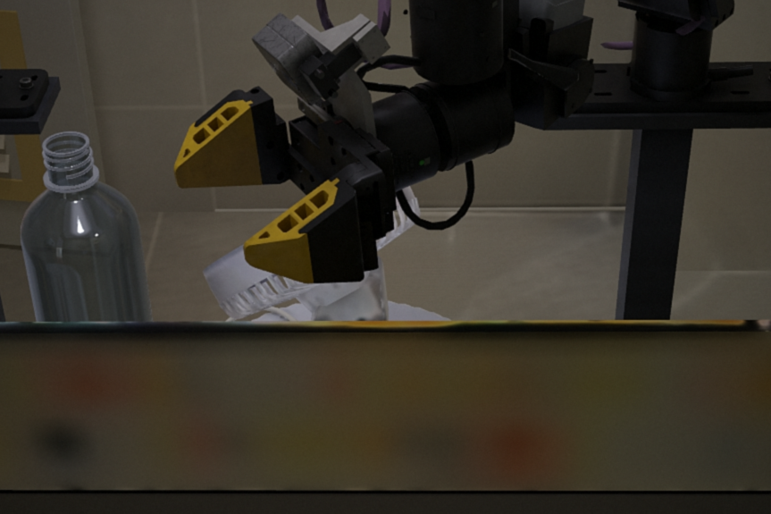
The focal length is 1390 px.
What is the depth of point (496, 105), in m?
0.862
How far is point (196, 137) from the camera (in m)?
0.866
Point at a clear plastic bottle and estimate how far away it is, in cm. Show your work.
Position in the image: (66, 225)
Edges: (20, 238), (139, 222)
Size in the image = √((139 − 20)² + (238 − 222)²) = 120 px
True size ≈ 6.5 cm
Depth = focal length × true size / size in the image = 1390 × 6.5 / 120 = 75.3 cm
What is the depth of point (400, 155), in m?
0.838
